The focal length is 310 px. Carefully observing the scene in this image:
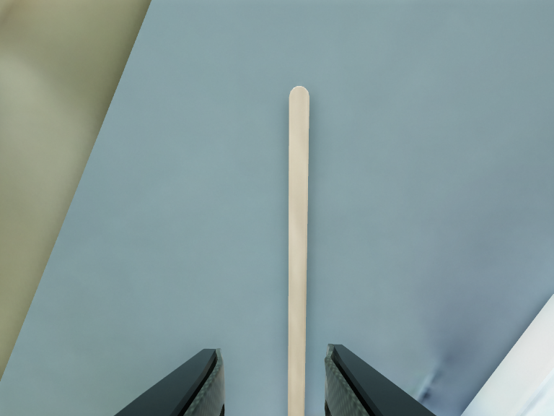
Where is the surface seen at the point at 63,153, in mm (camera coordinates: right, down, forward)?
(-76, -19, 111)

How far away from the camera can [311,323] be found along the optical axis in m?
0.108

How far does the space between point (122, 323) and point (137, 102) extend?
2.95 inches

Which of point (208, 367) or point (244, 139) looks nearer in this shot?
point (208, 367)

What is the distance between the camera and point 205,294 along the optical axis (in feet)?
0.349

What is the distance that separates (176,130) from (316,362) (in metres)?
0.092

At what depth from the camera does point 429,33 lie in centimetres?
9.0

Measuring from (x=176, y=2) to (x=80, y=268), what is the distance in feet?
0.294

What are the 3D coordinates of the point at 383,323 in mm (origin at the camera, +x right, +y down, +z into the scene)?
(37, 40, 107)

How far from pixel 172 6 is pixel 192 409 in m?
0.099

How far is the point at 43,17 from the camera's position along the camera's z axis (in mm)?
102

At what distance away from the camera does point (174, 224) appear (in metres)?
0.102

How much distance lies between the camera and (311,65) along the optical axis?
9.2 centimetres

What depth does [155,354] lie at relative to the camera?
11.1 centimetres

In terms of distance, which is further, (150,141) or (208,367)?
(150,141)

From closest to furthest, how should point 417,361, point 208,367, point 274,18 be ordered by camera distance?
point 208,367, point 274,18, point 417,361

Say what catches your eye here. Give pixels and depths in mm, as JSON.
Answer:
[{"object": "wooden stirrer", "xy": [296, 159], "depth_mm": 95}]

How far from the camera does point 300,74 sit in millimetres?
92
